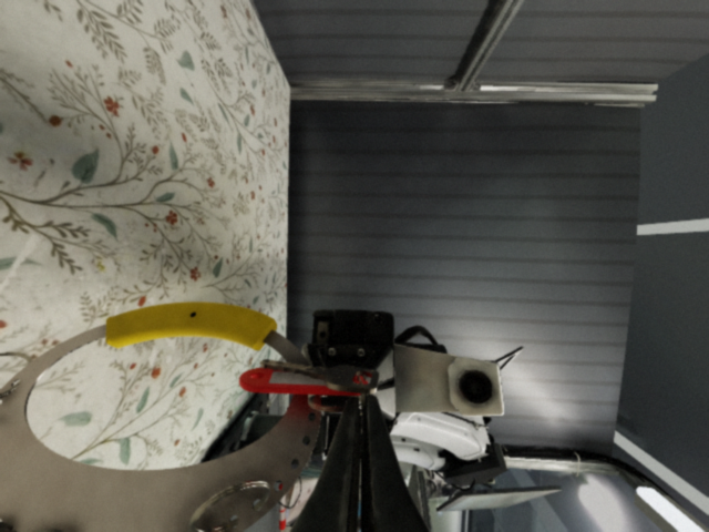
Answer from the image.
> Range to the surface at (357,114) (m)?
0.721m
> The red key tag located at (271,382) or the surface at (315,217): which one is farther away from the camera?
the surface at (315,217)
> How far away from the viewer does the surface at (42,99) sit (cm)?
17.0cm
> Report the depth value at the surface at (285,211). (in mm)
667mm
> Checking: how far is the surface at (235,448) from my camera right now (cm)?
41.2cm
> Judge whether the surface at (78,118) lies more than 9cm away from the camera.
yes
